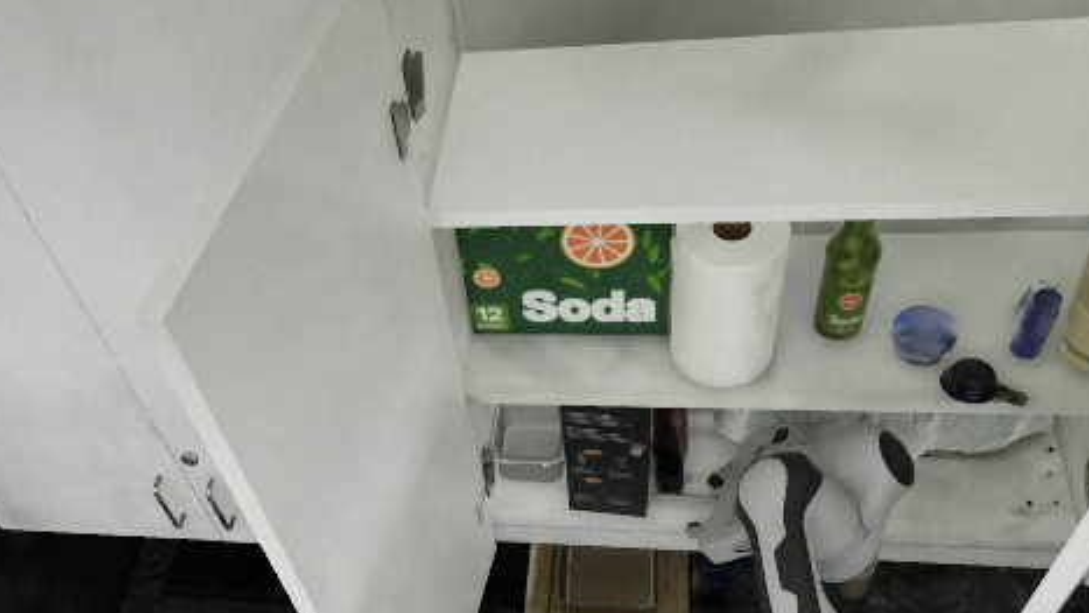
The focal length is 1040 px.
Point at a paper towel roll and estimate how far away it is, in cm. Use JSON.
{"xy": [742, 325], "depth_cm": 112.4}
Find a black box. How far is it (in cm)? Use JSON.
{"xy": [616, 467], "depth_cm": 134.8}
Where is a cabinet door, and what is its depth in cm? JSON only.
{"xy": [325, 283], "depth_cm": 81.7}
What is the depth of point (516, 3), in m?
1.133
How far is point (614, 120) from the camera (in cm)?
107.8
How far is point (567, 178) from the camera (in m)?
1.037
